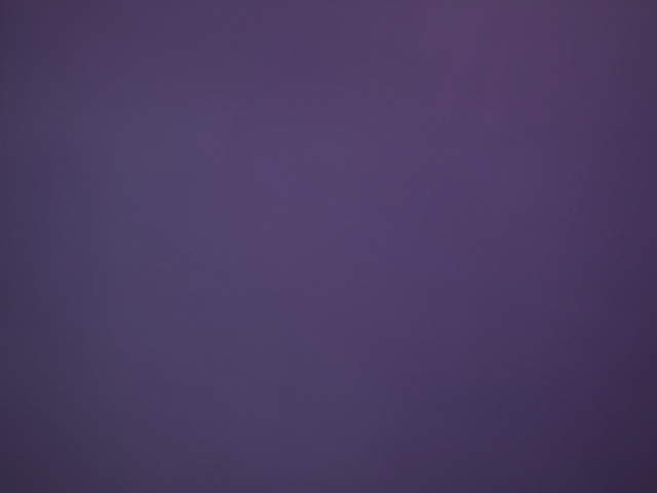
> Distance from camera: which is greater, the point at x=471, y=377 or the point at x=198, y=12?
The point at x=198, y=12.
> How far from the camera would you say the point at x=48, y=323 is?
18.2 cm.
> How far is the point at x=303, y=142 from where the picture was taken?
16.1 cm.
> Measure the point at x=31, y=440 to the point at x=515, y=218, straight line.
14.3 cm.
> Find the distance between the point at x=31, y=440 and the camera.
18.1 cm.
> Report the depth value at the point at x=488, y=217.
14.5 cm.
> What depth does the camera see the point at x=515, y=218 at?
14.3 cm.
